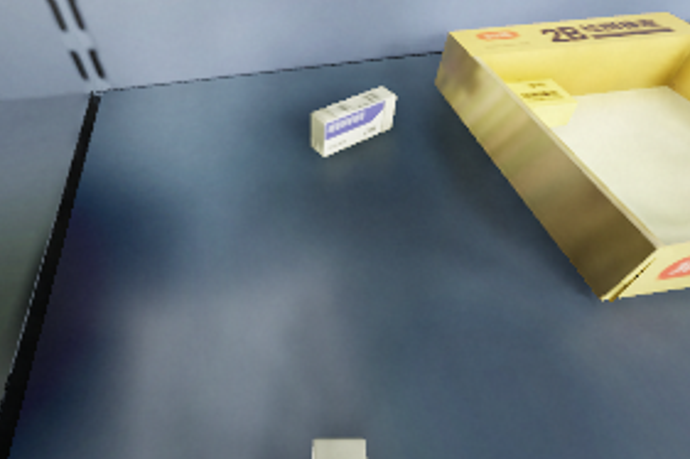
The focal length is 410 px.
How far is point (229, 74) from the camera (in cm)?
24.5
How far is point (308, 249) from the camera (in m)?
0.15
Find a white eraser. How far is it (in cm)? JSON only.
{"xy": [369, 121], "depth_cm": 19.1}
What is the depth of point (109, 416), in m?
0.12
